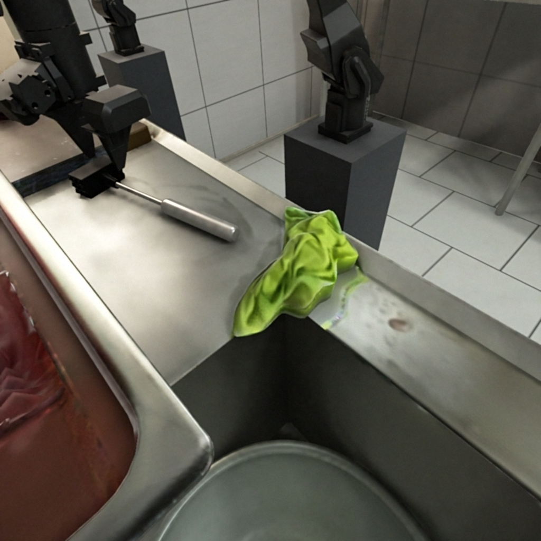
distance the green cloth at column 304, row 262 and the black meat mallet at column 92, row 182 About 31.5 centimetres.
Next: the green cloth at column 304, row 262 or the black meat mallet at column 92, row 182, which is closer to the camera? The green cloth.
i need the depth for pixel column 138, row 131 About 53.7 centimetres.
